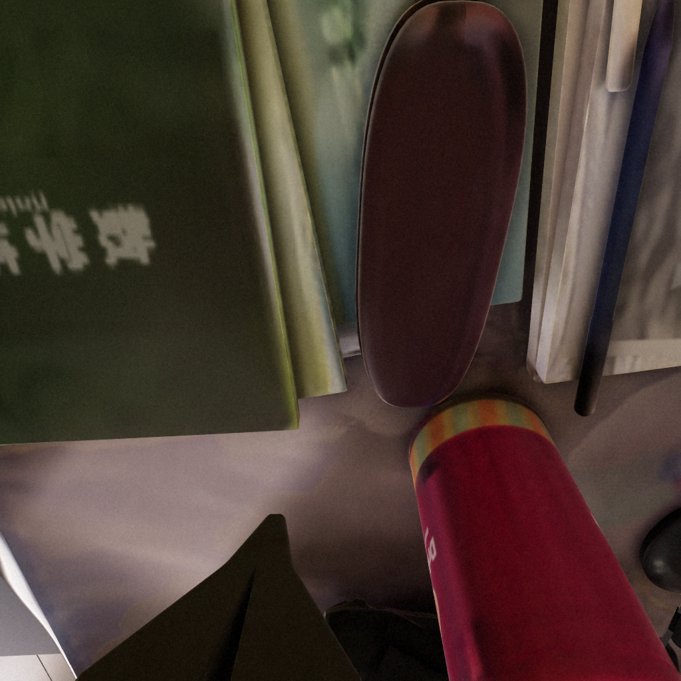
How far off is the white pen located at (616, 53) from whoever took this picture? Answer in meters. 0.170 metres
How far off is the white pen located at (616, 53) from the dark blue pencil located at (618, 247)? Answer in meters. 0.067 metres
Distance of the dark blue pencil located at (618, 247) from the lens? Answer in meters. 0.201 metres
